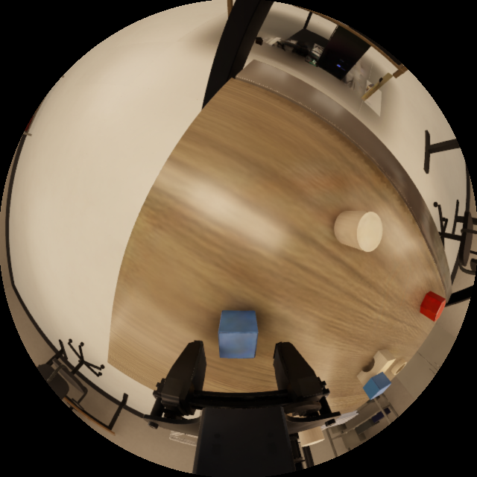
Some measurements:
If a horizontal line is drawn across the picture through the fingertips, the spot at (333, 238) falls above it.
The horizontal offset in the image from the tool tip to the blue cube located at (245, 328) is 4 millimetres to the right.
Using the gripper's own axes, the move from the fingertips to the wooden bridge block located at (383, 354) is 221 millimetres to the right, 96 millimetres down and 20 millimetres forward.
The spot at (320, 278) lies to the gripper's right.
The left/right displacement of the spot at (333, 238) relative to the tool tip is 77 millimetres to the right.
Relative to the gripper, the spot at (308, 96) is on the right.
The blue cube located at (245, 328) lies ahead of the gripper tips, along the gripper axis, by 7 millimetres.
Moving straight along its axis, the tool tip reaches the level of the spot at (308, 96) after 29 millimetres.
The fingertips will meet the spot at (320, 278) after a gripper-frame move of 69 millimetres to the right, 47 millimetres up and 32 millimetres forward.
